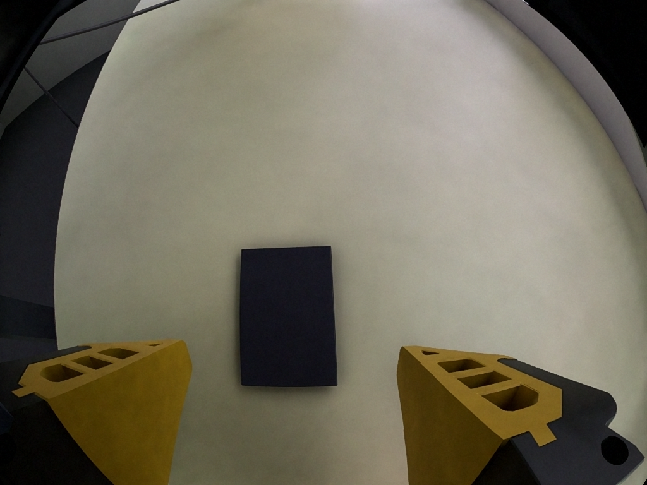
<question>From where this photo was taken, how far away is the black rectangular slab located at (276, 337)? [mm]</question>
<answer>128 millimetres.</answer>
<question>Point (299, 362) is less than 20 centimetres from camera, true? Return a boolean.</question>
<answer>True</answer>
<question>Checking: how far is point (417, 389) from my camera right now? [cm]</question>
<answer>6.4 centimetres.</answer>
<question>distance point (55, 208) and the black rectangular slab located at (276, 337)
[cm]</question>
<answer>170.8 centimetres.</answer>
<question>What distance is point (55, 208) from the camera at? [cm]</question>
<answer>100.4 centimetres.</answer>
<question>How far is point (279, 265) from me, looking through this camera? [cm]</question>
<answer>13.9 centimetres.</answer>
